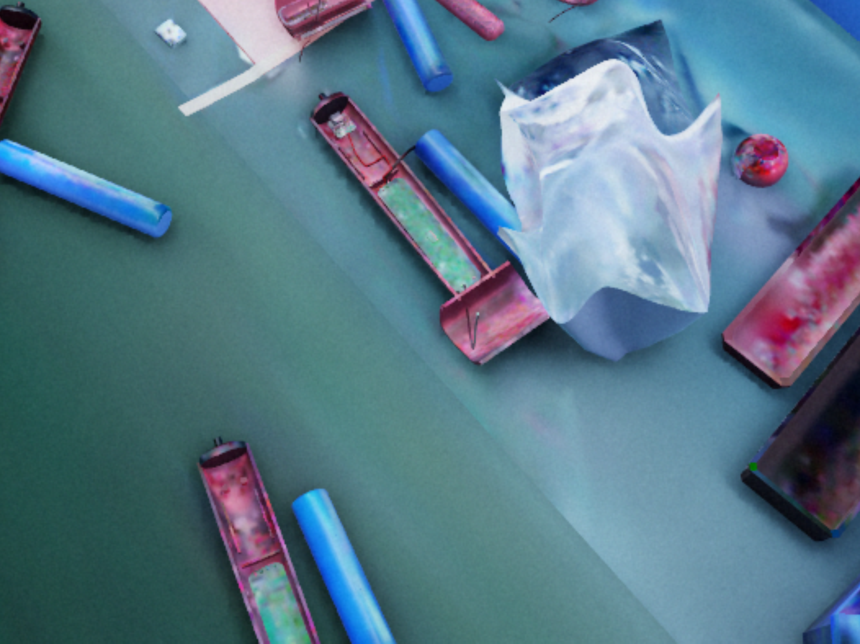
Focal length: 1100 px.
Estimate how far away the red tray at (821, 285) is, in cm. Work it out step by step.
Real size ≈ 5.6 cm
Edges: (796, 250), (859, 303)
Size in pixels = √((859 - 796)² + (303 - 250)²) = 82 px
Distance from the camera = focal length × real size / size in pixels = 1100 × 5.6 / 82 = 75.1 cm
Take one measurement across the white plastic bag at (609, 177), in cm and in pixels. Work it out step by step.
Real size ≈ 20.3 cm
Edges: (608, 60), (611, 360)
Size in pixels = √((611 - 608)² + (360 - 60)²) = 300 px
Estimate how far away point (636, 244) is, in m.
0.670
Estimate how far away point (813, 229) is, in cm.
78.3
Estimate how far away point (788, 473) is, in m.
0.709
